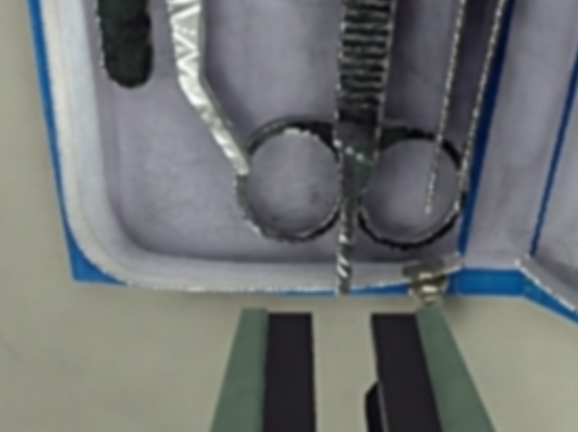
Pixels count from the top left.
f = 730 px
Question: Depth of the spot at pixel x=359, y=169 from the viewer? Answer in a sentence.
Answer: From where the picture was taken, the spot at pixel x=359, y=169 is about 13.7 centimeters away.

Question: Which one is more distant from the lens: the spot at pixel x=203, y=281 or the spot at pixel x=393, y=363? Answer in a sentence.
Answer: Of the two, the spot at pixel x=203, y=281 and the spot at pixel x=393, y=363, the farther is the spot at pixel x=203, y=281.

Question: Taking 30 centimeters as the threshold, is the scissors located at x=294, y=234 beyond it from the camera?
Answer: No.

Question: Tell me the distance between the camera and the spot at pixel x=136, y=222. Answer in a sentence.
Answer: In this image, the depth of the spot at pixel x=136, y=222 is roughly 15.3 centimeters.

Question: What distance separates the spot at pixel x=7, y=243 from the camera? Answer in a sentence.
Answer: From where the picture was taken, the spot at pixel x=7, y=243 is about 15.7 centimeters away.

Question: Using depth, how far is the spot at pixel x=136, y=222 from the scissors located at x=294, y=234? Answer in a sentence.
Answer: A string stretched from the spot at pixel x=136, y=222 to the scissors located at x=294, y=234 would measure 3.3 centimeters.

